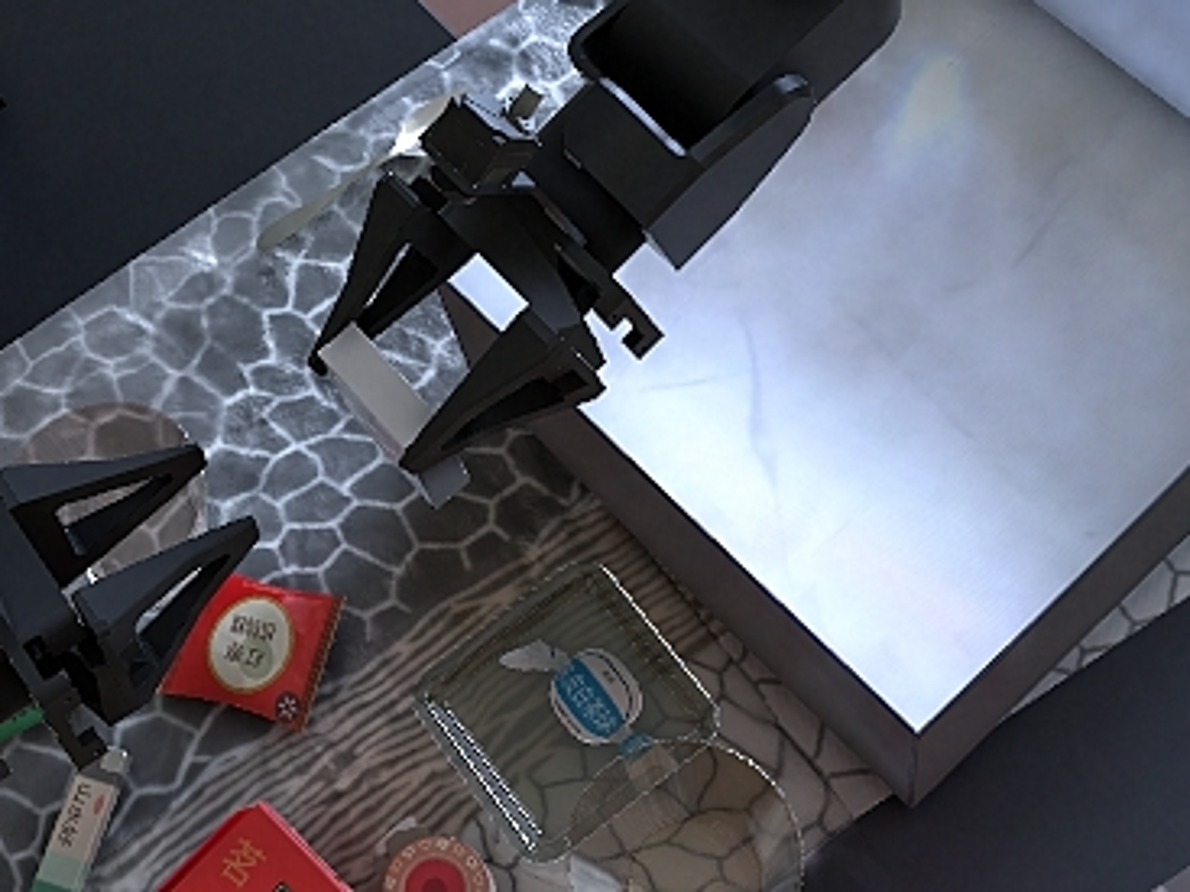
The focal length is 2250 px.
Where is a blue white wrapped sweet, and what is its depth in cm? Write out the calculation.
Position in the image: (591, 695)
Opposite edges: (561, 718), (619, 660)
Size in pixels = √((619 - 561)² + (718 - 660)²) = 82 px
Actual size ≈ 3.5 cm
Depth = focal length × actual size / size in pixels = 2250 × 3.5 / 82 = 96.0 cm
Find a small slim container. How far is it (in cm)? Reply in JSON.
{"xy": [72, 835], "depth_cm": 98.0}
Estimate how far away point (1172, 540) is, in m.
0.95
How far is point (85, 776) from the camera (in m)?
0.99
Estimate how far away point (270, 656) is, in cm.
99.8
